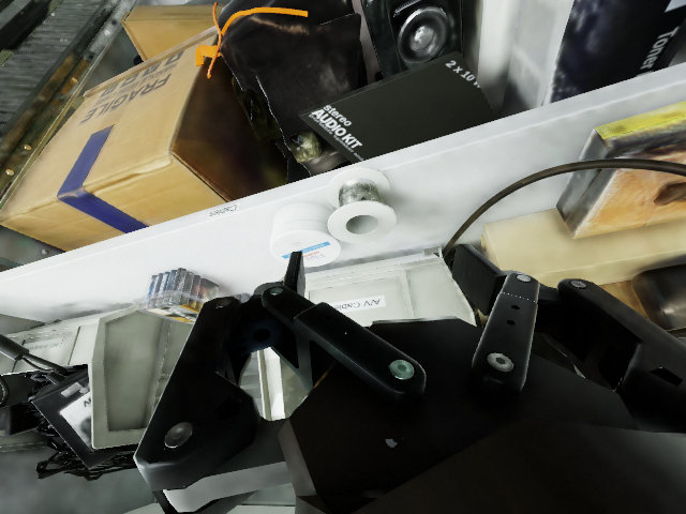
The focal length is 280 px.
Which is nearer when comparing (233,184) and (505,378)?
(505,378)

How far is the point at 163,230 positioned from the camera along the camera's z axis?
27.0cm

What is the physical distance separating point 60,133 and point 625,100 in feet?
2.48

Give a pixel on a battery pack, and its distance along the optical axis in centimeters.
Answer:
[192, 291], 32.9 centimeters

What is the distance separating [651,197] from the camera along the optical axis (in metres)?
0.20

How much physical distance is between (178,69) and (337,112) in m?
0.31

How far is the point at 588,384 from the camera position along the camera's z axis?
7.1cm

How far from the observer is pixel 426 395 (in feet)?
0.22

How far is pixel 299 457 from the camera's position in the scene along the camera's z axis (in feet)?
0.19

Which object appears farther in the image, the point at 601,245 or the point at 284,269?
the point at 284,269

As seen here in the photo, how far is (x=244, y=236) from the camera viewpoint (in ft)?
0.91

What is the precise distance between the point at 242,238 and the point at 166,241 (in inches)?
2.96

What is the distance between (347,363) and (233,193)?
39.0cm

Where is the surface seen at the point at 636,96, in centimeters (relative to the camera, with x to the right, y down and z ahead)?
(18.2, -9.9, 17.2)

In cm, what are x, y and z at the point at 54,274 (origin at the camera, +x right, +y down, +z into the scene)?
(-33.7, 2.1, 32.3)

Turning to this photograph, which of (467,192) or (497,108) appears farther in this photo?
(497,108)

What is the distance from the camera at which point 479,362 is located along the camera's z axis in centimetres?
6.9

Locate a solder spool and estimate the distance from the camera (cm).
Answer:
[348, 189], 21.2 cm

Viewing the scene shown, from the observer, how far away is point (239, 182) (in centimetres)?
42.9
